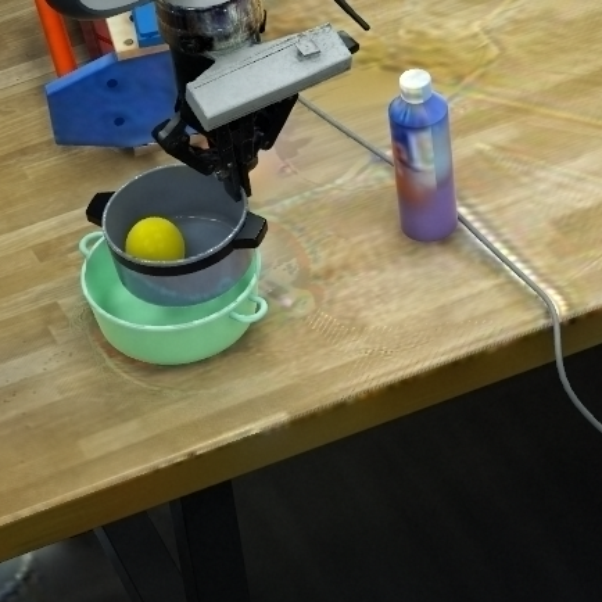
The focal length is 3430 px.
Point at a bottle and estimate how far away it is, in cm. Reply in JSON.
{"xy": [419, 139], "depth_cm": 292.4}
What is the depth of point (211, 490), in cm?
310.1
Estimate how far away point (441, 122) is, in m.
2.92
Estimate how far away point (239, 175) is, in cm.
288.5
